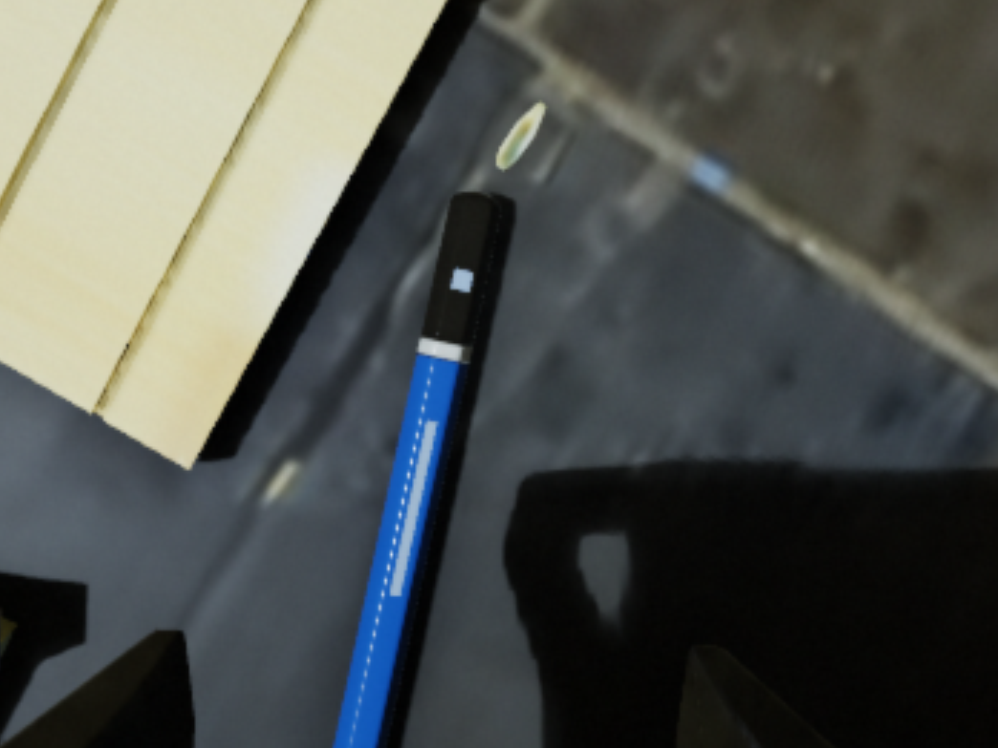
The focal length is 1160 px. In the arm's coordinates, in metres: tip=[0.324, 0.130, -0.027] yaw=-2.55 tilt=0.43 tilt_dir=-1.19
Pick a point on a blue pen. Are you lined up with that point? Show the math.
Blue pen: at (382, 646)
Spot straight below the gripper: (406, 556)
Offset right in the image: about -0.003 m
Offset up in the image: about -0.014 m
Image right, in the arm's axes = (cos(yaw), sin(yaw)) = (cos(-2.55), sin(-2.55)) = (-0.830, -0.558)
Image up, in the arm's axes = (-sin(yaw), cos(yaw)) = (0.558, -0.830)
Move = offset right * image right + offset up * image up = -0.003 * (-0.830, -0.558) + (-0.014) * (0.558, -0.830) = (-0.005, 0.013) m
Goal = tip + move = (0.324, 0.130) + (-0.005, 0.013) = (0.319, 0.143) m
Length of the move = sqrt((-0.005)^2 + 0.013^2) = 0.014 m
Lined up (within 0.02 m)? 0.014 < 0.02, so yes
